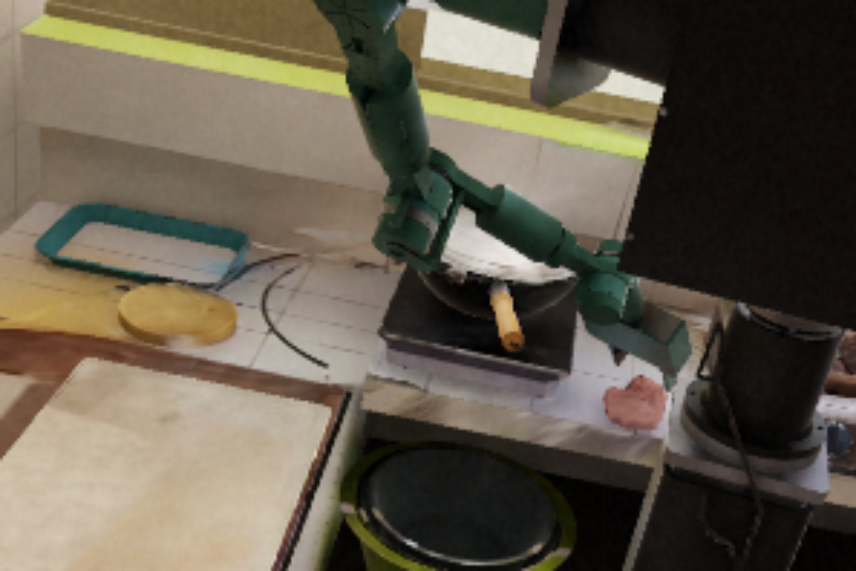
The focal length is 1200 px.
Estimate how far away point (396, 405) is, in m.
1.752
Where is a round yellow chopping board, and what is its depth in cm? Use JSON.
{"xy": [180, 324], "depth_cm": 180.2}
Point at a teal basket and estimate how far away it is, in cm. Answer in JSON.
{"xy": [105, 214], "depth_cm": 210.6}
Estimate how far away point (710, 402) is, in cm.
111.5
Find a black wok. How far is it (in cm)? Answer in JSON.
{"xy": [517, 298], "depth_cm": 173.5}
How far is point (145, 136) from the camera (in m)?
1.994
